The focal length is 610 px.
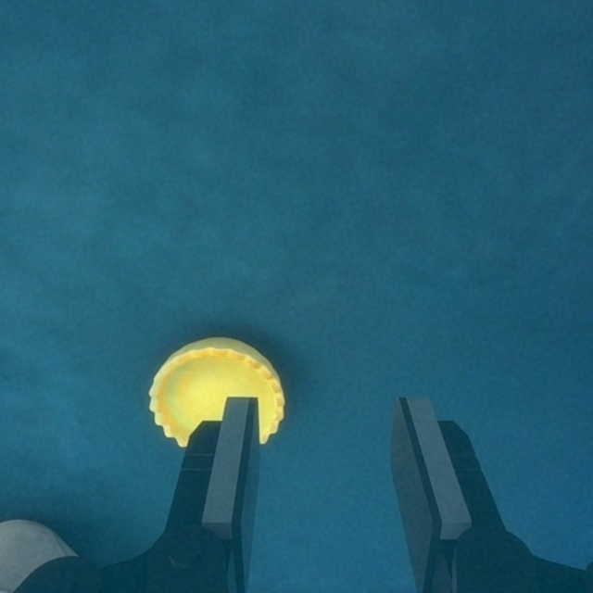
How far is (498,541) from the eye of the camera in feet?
0.31

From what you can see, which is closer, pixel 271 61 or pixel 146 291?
pixel 271 61

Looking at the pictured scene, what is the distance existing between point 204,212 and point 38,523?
16.4 centimetres

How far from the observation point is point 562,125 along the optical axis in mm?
183

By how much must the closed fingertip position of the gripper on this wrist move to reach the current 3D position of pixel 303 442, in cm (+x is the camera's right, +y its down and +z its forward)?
(-0.4, 2.6, 11.0)

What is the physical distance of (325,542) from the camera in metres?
0.27

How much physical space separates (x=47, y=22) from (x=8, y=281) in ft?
0.28

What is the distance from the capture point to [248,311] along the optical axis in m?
0.21

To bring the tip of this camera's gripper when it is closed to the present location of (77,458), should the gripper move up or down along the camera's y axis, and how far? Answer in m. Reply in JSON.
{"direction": "down", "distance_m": 0.033}

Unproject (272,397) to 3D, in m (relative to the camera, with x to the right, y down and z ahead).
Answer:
(-0.008, 0.036, 0.213)

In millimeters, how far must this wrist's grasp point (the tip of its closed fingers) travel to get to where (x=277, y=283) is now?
85

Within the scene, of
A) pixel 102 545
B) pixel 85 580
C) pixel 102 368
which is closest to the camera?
pixel 85 580

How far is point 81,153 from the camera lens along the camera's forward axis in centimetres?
18.8

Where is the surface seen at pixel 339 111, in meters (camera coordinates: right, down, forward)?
(0.013, -0.055, 0.181)

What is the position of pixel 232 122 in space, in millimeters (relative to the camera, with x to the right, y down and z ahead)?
(-19, -53, 183)

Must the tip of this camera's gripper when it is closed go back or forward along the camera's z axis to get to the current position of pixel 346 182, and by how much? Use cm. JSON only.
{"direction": "forward", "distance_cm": 5.8}

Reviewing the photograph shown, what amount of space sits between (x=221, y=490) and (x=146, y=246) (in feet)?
0.37

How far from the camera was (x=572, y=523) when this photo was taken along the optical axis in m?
0.27

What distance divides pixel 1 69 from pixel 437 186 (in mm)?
135

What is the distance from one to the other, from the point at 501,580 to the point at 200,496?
0.05m

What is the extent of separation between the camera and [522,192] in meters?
0.19

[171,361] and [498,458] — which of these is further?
[498,458]

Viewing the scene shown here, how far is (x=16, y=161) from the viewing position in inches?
7.44

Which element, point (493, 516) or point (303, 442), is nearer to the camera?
point (493, 516)

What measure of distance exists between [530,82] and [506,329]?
8.5 centimetres

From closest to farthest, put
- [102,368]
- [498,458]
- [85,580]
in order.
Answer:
[85,580] → [102,368] → [498,458]

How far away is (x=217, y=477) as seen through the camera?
11.1 cm
